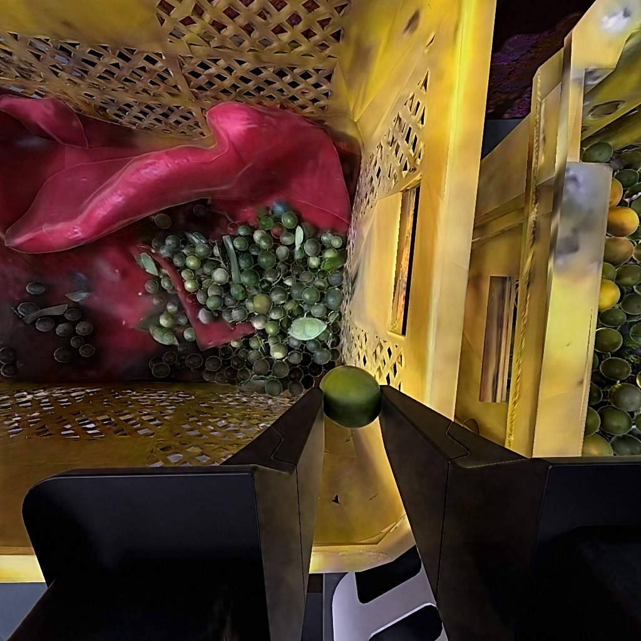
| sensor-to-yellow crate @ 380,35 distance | 21 cm |
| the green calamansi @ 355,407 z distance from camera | 10 cm |
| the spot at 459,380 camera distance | 30 cm |
